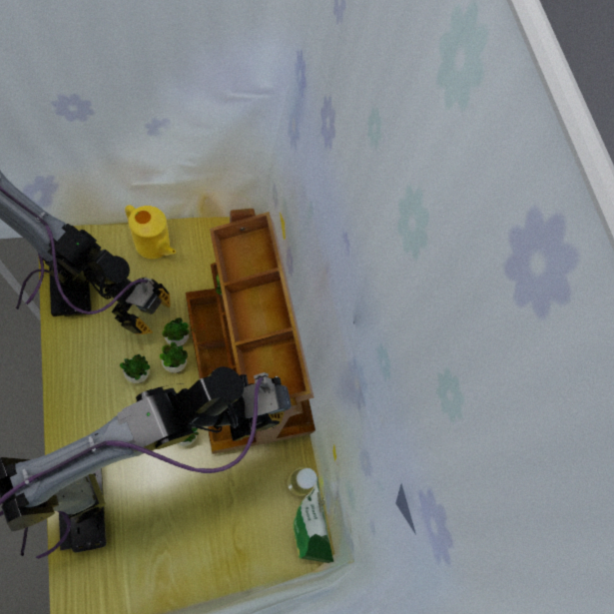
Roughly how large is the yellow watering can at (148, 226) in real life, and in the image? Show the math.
True span ≈ 14.2 cm
Endpoints: (142, 205), (157, 258)
Apparent span = √((157 − 142)² + (258 − 205)²) = 55 px
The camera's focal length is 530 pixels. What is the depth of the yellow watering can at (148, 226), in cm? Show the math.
Depth = focal length × true span / apparent span = 530 × 14.2 / 55 = 136.8 cm
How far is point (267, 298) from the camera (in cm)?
106.4
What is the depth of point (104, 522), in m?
1.170
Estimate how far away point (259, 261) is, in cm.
108.8
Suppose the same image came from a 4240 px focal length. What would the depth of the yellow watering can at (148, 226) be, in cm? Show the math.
Depth = focal length × true span / apparent span = 4240 × 14.2 / 55 = 1094.7 cm
